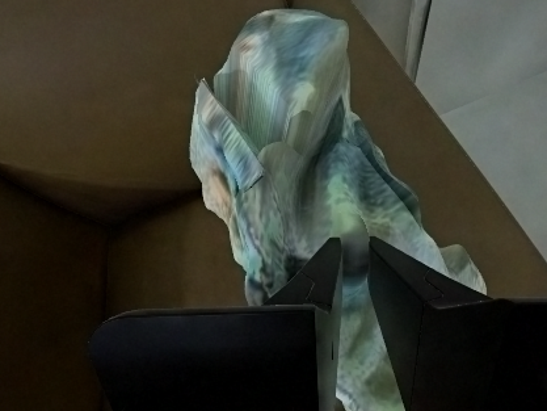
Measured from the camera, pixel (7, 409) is 442 mm away.
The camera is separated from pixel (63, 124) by 508 mm.
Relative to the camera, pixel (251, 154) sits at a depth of 110 mm.
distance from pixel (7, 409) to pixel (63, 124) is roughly 398 mm
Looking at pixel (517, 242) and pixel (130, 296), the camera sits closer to pixel (517, 242).
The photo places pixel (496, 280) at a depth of 212 mm.
